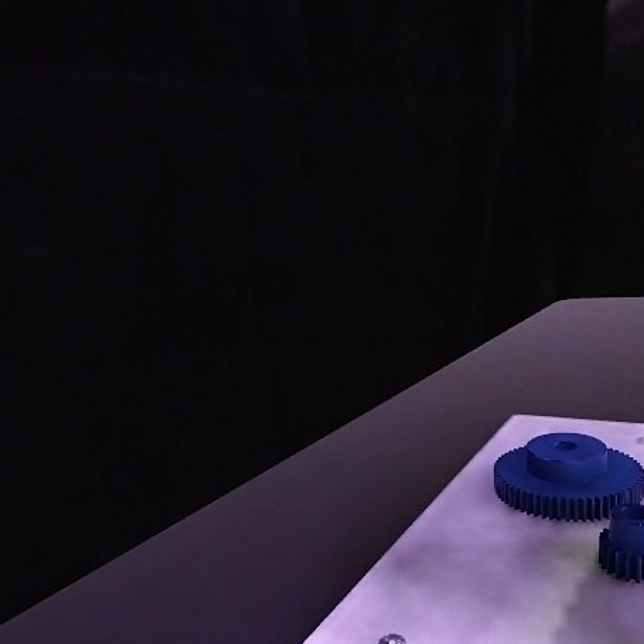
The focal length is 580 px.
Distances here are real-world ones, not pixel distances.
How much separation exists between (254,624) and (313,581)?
0.105ft

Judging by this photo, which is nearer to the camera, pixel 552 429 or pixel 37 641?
pixel 37 641

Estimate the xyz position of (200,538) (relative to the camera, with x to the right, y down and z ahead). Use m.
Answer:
(-0.059, 0.106, 0.270)

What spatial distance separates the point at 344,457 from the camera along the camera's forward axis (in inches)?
13.56

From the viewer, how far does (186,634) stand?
0.200 meters

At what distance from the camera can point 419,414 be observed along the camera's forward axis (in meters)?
0.404

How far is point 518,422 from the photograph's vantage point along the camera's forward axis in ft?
1.128

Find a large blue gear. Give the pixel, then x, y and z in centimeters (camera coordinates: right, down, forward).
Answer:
(564,477), at (10.3, 6.7, 24.1)

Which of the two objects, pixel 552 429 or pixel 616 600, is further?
pixel 552 429

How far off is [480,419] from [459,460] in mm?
66

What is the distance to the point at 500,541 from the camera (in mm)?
222

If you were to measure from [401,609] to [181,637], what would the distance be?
0.081m

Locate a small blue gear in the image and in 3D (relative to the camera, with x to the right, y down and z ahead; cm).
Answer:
[636, 534], at (10.5, 7.2, 18.7)

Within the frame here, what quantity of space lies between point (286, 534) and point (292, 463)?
8.5 centimetres

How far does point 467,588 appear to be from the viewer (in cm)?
19.5

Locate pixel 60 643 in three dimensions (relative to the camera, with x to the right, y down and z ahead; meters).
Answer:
(-0.099, 0.122, 0.204)

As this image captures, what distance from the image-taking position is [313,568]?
0.762ft

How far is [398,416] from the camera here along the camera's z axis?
1.326 ft
